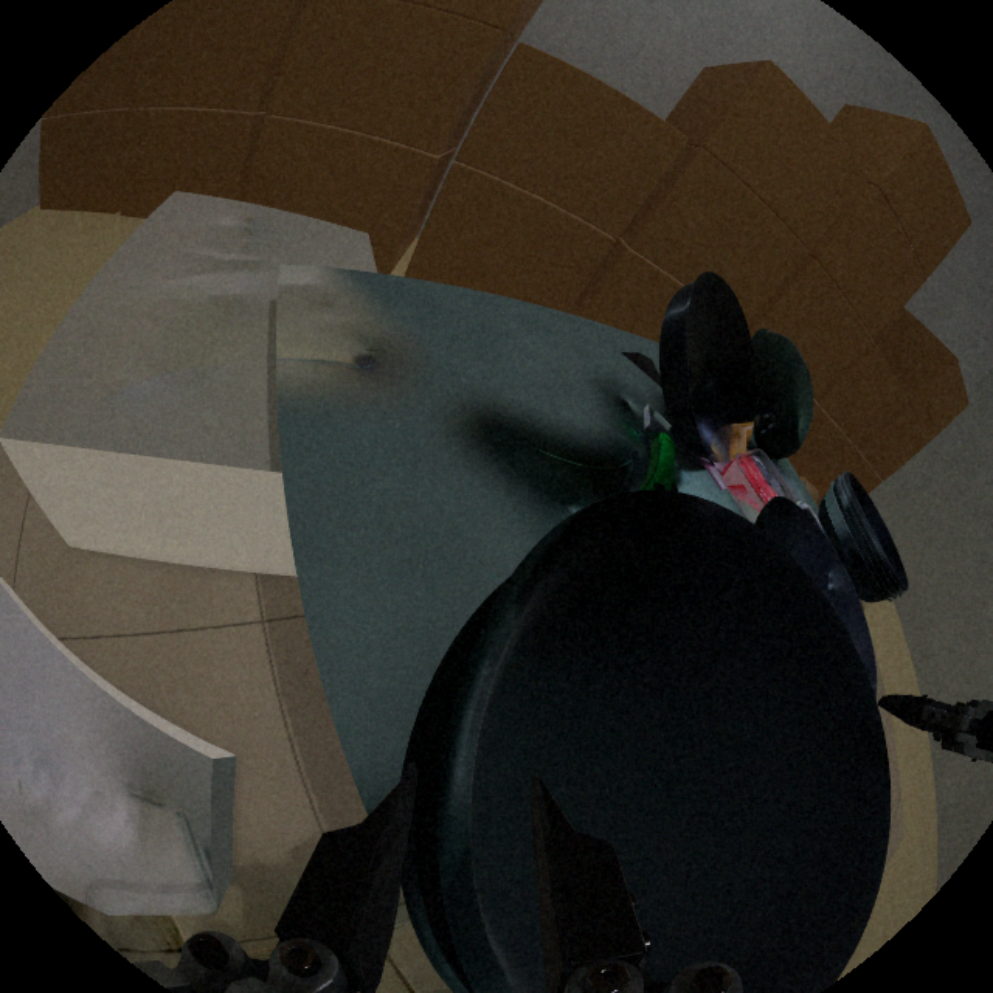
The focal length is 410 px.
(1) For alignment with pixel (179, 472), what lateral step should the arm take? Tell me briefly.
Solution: Best guess: 288 millimetres left.
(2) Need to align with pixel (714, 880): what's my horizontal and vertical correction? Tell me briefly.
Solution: Approximately 141 millimetres right and 162 millimetres down.
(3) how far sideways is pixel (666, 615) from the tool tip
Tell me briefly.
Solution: About 122 millimetres right.
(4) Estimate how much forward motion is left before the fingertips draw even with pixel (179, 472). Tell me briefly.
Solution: Approximately 208 millimetres.
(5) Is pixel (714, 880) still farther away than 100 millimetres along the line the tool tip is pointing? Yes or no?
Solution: no
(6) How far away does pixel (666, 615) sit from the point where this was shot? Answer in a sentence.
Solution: It's 255 millimetres away.
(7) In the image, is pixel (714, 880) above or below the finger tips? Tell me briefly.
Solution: In the image, pixel (714, 880) is below the finger tips.
